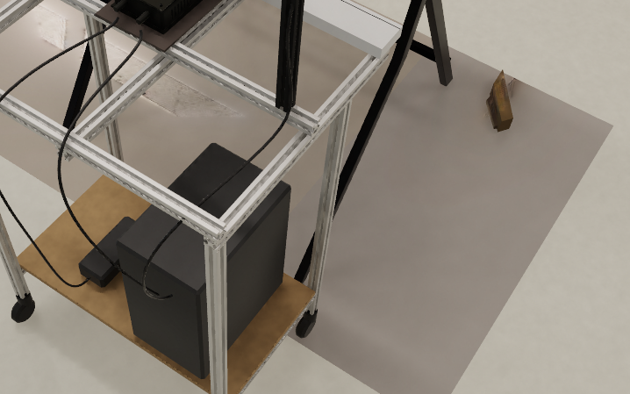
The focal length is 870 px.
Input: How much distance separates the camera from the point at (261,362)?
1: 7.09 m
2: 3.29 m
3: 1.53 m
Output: 3
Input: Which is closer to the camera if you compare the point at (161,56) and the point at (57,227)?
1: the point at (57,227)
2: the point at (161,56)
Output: 2
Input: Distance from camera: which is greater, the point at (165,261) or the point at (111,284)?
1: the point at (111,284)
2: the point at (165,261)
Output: 1
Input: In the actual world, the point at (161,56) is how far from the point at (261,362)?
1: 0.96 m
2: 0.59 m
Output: 2
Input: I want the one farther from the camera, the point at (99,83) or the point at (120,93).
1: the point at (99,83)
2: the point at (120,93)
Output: 1
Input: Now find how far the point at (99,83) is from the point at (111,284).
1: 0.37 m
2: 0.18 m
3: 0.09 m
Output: 1
